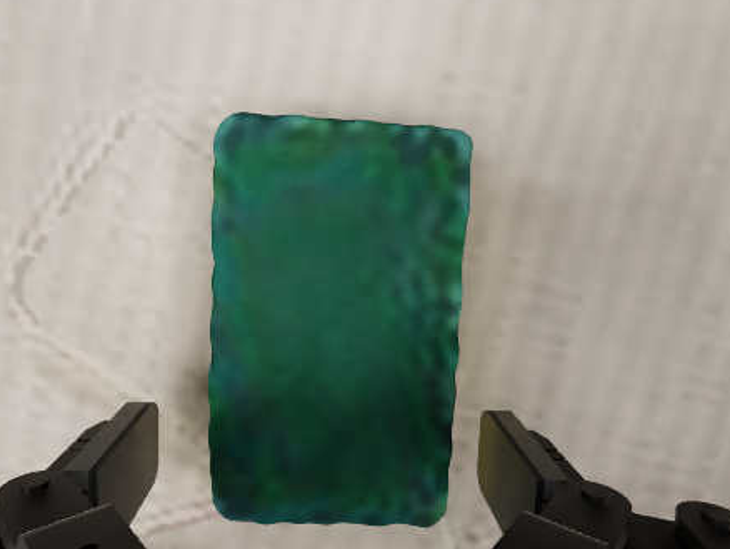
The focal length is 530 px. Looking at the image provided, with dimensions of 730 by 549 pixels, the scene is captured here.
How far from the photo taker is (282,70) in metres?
0.152

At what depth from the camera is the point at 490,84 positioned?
157 mm

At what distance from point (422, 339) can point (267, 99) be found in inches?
3.23

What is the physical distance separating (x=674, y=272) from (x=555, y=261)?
3.7 centimetres

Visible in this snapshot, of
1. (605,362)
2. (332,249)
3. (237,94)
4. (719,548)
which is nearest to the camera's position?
(719,548)

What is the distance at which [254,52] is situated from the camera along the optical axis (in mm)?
151

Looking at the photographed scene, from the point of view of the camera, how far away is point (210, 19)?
14.8cm

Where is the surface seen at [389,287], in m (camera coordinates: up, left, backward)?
(-0.003, -0.006, -0.133)

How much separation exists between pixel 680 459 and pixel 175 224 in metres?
0.178

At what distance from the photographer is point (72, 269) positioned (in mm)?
157

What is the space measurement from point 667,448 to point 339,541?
111 millimetres

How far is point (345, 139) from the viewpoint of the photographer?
0.414ft

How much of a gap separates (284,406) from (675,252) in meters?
0.128

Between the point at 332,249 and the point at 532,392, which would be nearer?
the point at 332,249

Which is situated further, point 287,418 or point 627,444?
point 627,444

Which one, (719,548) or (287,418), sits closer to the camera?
(719,548)

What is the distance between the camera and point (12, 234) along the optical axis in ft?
0.506

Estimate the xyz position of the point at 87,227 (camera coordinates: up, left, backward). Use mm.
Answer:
(14, 83, -155)

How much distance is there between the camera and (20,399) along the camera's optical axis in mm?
162

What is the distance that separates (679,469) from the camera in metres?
0.180

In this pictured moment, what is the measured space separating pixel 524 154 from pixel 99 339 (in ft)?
0.464

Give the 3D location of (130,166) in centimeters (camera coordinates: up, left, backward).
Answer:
(3.2, 6.9, -15.3)

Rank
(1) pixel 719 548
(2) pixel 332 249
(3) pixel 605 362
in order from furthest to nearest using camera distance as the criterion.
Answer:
(3) pixel 605 362
(2) pixel 332 249
(1) pixel 719 548
